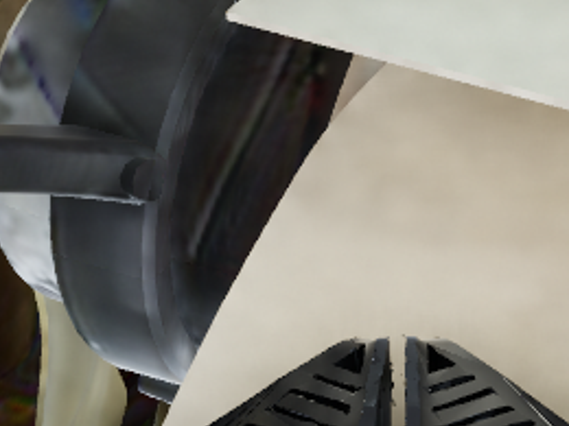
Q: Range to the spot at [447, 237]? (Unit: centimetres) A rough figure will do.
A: 12 centimetres.
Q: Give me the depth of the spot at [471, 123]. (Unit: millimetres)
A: About 129 millimetres from the camera.
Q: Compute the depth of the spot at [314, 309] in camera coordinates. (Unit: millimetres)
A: 117 millimetres from the camera.
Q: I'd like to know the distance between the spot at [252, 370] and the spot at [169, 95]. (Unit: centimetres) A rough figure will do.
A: 8 centimetres or so.
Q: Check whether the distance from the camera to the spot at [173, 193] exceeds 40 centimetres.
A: nope
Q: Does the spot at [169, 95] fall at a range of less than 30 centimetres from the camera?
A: yep
